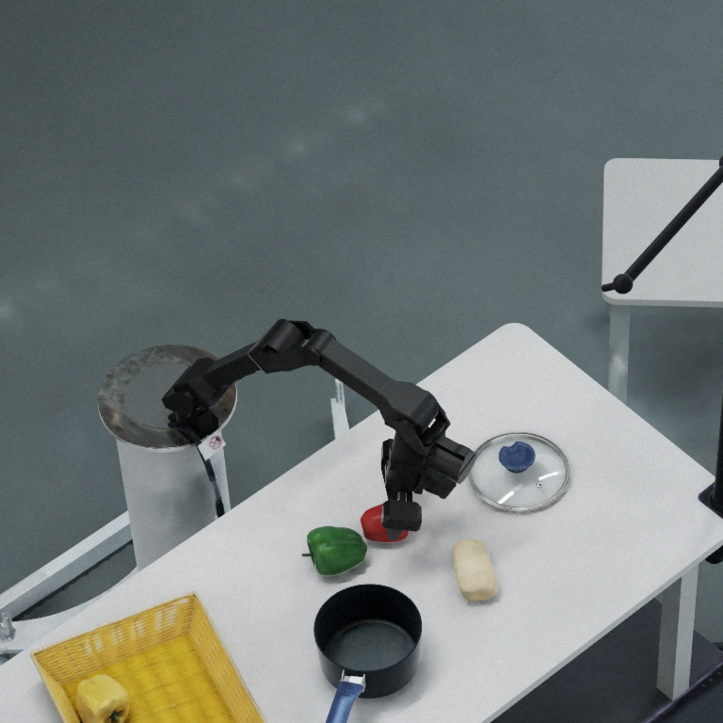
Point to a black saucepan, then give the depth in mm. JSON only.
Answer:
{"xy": [387, 650], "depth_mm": 4354}

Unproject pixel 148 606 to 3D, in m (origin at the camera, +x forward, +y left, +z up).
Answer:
(4.350, 0.338, -0.389)

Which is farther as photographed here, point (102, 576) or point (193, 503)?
point (102, 576)

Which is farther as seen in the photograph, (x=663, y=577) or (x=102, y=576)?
(x=102, y=576)

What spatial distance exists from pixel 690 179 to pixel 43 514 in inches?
57.59

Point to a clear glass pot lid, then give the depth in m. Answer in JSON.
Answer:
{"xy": [508, 476], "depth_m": 4.557}

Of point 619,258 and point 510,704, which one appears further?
point 619,258

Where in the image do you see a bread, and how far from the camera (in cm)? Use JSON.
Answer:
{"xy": [471, 579], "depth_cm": 439.6}

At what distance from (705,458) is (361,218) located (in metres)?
0.998

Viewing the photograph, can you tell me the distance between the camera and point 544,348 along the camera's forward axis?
187.91 inches

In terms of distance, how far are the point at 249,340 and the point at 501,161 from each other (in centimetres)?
75.8

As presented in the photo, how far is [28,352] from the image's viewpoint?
5834 mm

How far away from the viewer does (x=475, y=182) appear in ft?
20.074

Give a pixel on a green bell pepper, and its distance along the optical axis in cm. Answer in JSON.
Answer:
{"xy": [352, 550], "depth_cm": 443.6}

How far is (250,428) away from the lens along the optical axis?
566.6 cm

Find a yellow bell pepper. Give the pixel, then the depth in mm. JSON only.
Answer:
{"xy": [102, 707], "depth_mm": 4231}

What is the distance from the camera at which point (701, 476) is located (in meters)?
4.568

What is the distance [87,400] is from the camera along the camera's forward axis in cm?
573.7

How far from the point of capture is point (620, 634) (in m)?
4.950

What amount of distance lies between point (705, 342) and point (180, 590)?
1.714 m

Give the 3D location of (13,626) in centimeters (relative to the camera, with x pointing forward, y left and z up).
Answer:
(521.9, 66.1, -50.4)

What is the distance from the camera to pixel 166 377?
15.671ft
